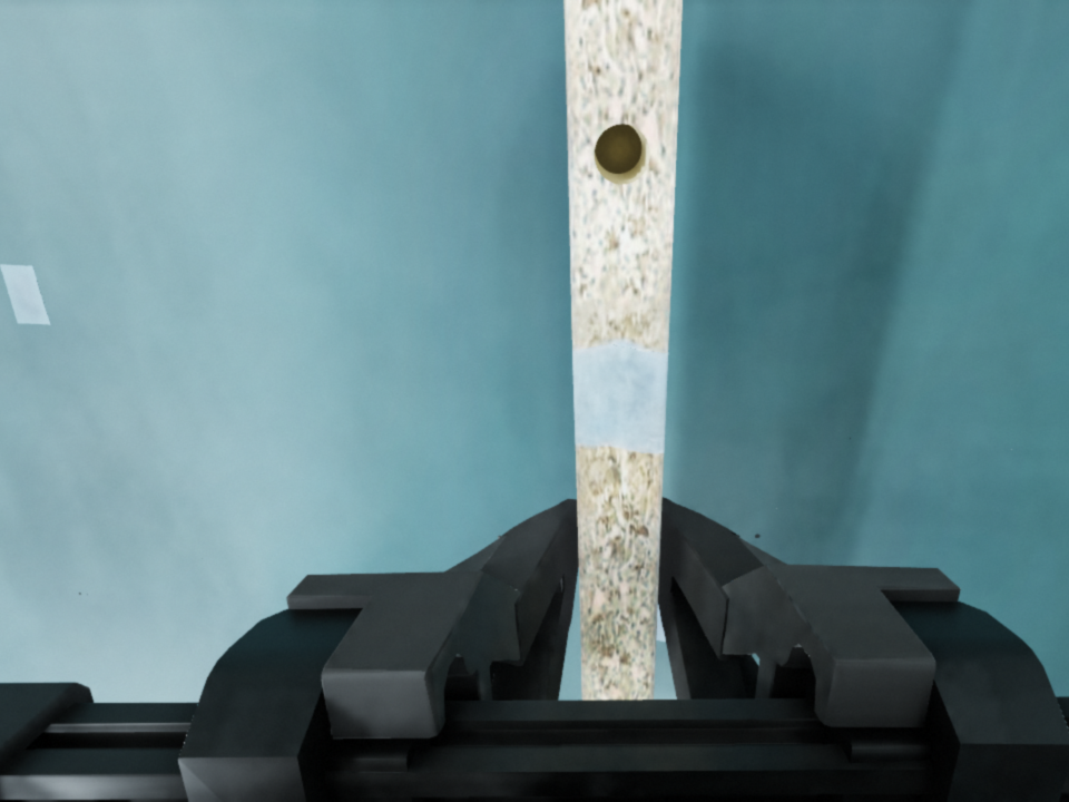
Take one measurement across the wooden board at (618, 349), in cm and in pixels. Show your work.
Real size ≈ 1.6 cm
Edge pixels: (572, 349), (667, 349)
Apparent size = 667 − 572 = 95 px
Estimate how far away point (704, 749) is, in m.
0.066
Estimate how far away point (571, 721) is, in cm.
7.0
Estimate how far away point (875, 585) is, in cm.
7.8
